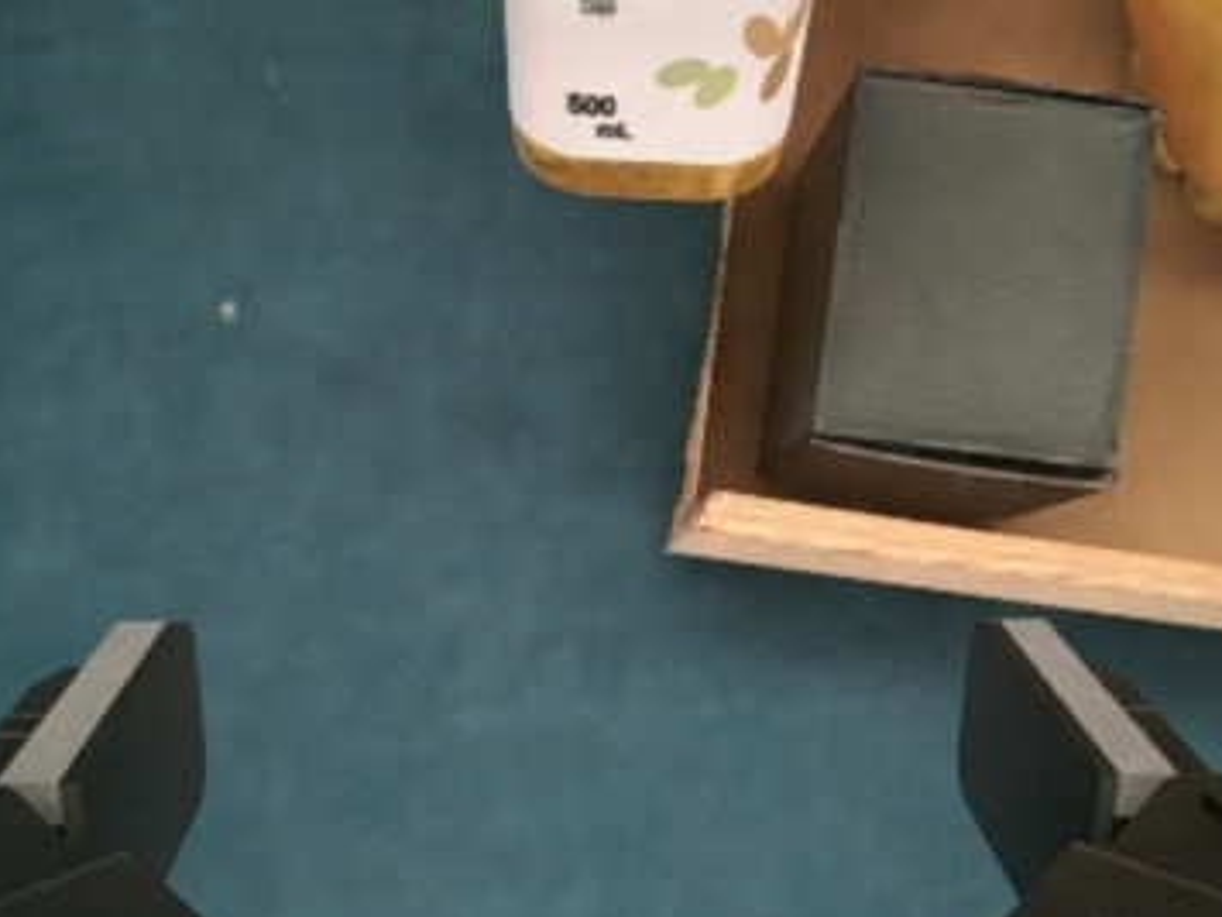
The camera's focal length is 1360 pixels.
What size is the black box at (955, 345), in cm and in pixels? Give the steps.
True size ≈ 13.2 cm
Edge pixels: (934, 508), (990, 75)
Apparent size = √((990 − 934)² + (508 − 75)²) = 437 px
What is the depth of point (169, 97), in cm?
46.5
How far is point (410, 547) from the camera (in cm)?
45.9
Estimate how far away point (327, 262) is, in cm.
46.5
